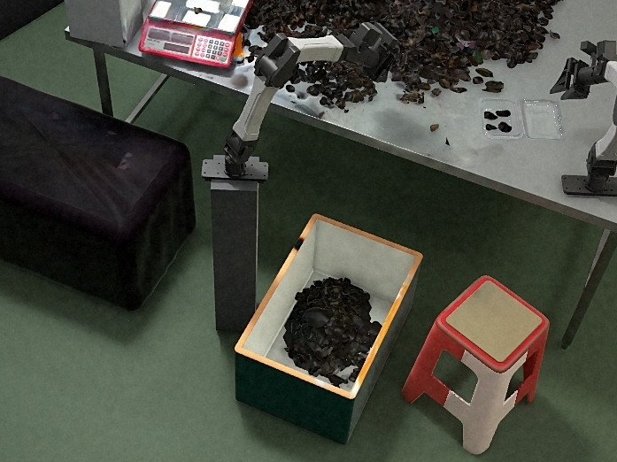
Euclidean distance the orange-rimmed container at (335, 324) to the black covered crate at (77, 180) (m): 1.02
camera-to-orange-rimmed container at (335, 324) distance (m): 3.68
estimated depth of the beige square panel at (490, 321) (m): 3.25
the clear plastic box at (549, 111) depth estimate (m): 3.37
